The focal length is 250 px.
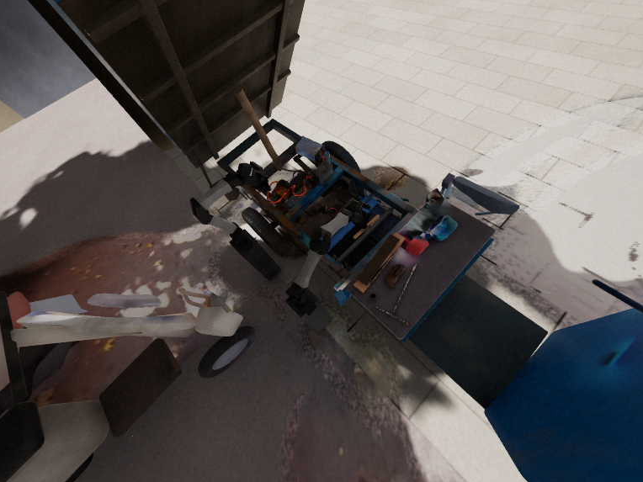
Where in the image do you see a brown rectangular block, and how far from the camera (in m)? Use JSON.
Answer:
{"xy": [382, 253], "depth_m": 1.267}

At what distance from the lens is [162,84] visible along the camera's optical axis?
98.7 cm

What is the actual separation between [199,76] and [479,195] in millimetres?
1456

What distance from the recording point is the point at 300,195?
1.729m

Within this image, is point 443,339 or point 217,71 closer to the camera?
point 217,71

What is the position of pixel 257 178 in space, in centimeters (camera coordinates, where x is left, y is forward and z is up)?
(37.4, 145.5, 36.7)

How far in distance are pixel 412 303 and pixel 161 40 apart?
4.555ft

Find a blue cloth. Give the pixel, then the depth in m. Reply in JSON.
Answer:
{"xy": [438, 231], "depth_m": 1.251}

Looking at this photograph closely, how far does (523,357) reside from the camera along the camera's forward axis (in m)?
1.343

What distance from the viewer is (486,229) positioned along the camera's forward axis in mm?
1245

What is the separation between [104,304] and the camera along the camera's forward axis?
1.233 meters

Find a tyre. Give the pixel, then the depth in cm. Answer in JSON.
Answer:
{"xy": [263, 232], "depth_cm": 180.8}

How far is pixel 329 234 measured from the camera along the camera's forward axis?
1.205 metres

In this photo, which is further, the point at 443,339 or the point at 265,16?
the point at 443,339

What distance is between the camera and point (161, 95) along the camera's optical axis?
1.070 metres

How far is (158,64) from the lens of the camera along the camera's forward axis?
928mm

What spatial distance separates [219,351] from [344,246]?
1.015m

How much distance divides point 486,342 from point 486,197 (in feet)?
2.717

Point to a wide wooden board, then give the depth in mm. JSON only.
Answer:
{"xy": [358, 284], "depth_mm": 1235}

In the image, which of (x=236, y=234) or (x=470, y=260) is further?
(x=236, y=234)

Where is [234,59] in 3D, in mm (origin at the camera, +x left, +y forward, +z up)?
(434, 1233, 907)

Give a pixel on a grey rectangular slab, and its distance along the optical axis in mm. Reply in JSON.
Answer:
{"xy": [420, 294], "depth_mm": 1174}
